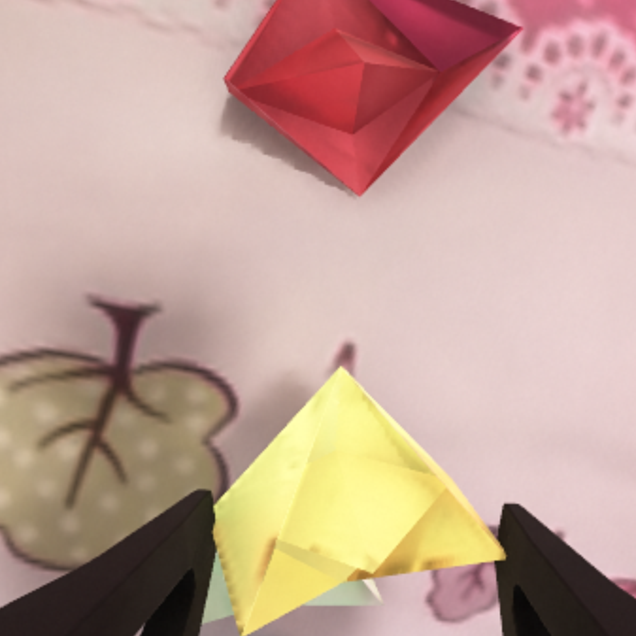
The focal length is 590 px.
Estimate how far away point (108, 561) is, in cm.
8.0
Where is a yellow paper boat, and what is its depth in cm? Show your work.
Location: (323, 478)
Edges: (213, 525), (432, 460)
Apparent size = √((432 - 213)² + (525 - 460)²) = 228 px
True size ≈ 4.4 cm
Distance from the camera = focal length · true size / apparent size = 590 · 4.4 / 228 = 11.4 cm
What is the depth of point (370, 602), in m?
0.167
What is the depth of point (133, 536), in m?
0.088
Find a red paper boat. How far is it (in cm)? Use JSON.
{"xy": [327, 61], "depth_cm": 12.6}
